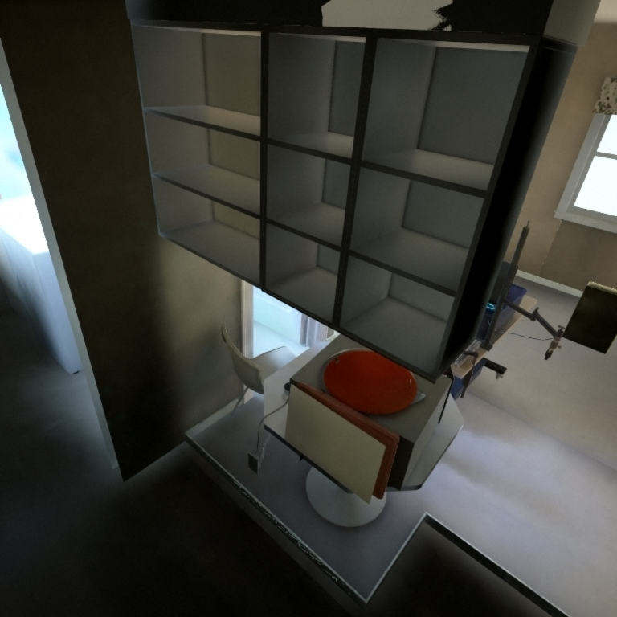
**Question:** Is the distance from the camera to the red round mat near (382,385) greater than the distance to the surface at (501,568)?
**Answer:** no

**Question:** Does the camera see the surface at (466,506) from a shorter distance than the rectangular panel near (362,452)?
**Answer:** no

**Question:** What is the distance between the camera and the surface at (263,349)?
**Answer:** 3.49 meters

**Question:** What's the z-distance of the surface at (444,363) from the camera?
**Answer:** 1.15 meters

**Question:** Where along the depth axis is the surface at (471,500), counting from the camera?
**Answer:** 2.41 meters

**Question:** What's the spatial distance between the rectangular panel near (362,452) and the red round mat near (382,385)?
**Answer:** 0.29 meters

**Question:** Give me the range from the camera to the surface at (83,96).
**Answer:** 1.44 meters

